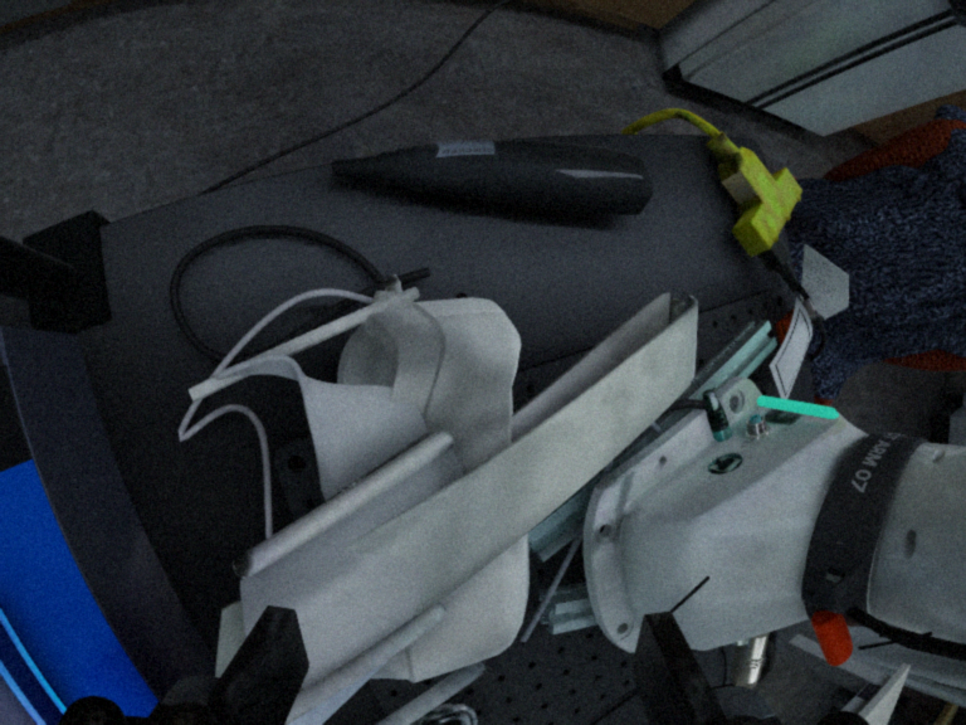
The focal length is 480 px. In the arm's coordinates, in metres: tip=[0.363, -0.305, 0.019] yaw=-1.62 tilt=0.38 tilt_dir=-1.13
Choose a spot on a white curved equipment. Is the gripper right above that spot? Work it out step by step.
White curved equipment: at (420, 564)
Where the gripper would land: (414, 535)
Gap right in the picture: about 0.003 m
Gap up in the picture: about -0.013 m
Picture right, in the arm's axes = (cos(yaw), sin(yaw)) = (cos(-1.62), sin(-1.62)) = (-0.049, -0.999)
Picture up, in the arm's axes = (-sin(yaw), cos(yaw)) = (0.999, -0.049)
Move = gap right * picture right + gap up * picture up = 0.003 * (-0.049, -0.999) + (-0.013) * (0.999, -0.049) = (-0.013, -0.002) m
Goal = tip + move = (0.363, -0.305) + (-0.013, -0.002) = (0.350, -0.307) m
Distance to move = sqrt((-0.013)^2 + (-0.002)^2) = 0.013 m
Lined up (within 0.02 m)? 0.013 < 0.02, so yes
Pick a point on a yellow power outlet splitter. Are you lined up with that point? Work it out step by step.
Yellow power outlet splitter: at (756, 188)
Where the gripper would land: (414, 535)
Gap right in the picture: about 0.314 m
Gap up in the picture: about 0.221 m
Picture right, in the arm's axes = (cos(yaw), sin(yaw)) = (cos(-1.62), sin(-1.62)) = (-0.049, -0.999)
Picture up, in the arm's axes = (-sin(yaw), cos(yaw)) = (0.999, -0.049)
Move = gap right * picture right + gap up * picture up = 0.314 * (-0.049, -0.999) + 0.221 * (0.999, -0.049) = (0.205, -0.325) m
Goal = tip + move = (0.363, -0.305) + (0.205, -0.325) = (0.568, -0.630) m
Distance to move = sqrt(0.205^2 + (-0.325)^2) = 0.384 m
Lined up (within 0.02 m)? 0.384 >= 0.02, so no
